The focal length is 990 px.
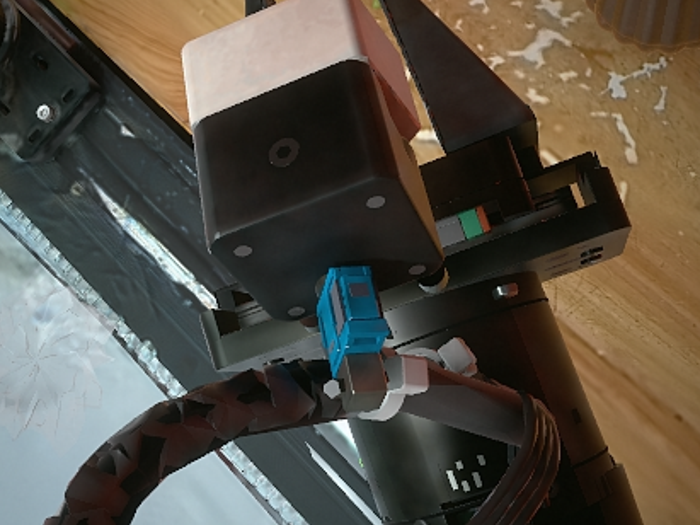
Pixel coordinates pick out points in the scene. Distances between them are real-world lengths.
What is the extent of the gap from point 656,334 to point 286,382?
46.4cm

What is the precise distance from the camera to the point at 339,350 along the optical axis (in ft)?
0.51

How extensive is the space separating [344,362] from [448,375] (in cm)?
2.6

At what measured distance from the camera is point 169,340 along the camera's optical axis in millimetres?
647

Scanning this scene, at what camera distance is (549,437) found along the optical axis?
0.570 ft

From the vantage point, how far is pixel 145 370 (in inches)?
25.91

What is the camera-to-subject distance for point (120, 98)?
0.68 meters

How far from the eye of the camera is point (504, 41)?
2.039ft

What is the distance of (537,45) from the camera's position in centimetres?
61.7

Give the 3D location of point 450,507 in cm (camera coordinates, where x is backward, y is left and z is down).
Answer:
(-22.5, -2.3, 5.5)

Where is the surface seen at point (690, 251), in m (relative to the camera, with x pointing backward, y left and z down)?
(-0.583, -0.196, -0.006)

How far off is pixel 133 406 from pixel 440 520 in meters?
0.46

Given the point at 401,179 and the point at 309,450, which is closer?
the point at 401,179

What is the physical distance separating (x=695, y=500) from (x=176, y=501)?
1.029ft

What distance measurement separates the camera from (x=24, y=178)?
68.5 cm

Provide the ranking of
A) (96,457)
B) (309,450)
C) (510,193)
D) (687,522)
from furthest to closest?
(309,450), (687,522), (510,193), (96,457)

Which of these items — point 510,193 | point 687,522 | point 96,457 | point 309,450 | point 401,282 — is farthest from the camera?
point 309,450

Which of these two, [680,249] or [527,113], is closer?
[527,113]

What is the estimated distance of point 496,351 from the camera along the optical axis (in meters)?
0.23

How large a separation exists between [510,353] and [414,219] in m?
0.08

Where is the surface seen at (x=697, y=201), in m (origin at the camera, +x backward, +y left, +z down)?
(-0.585, -0.200, -0.035)

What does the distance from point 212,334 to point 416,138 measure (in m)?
0.41

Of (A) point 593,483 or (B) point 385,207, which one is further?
(A) point 593,483
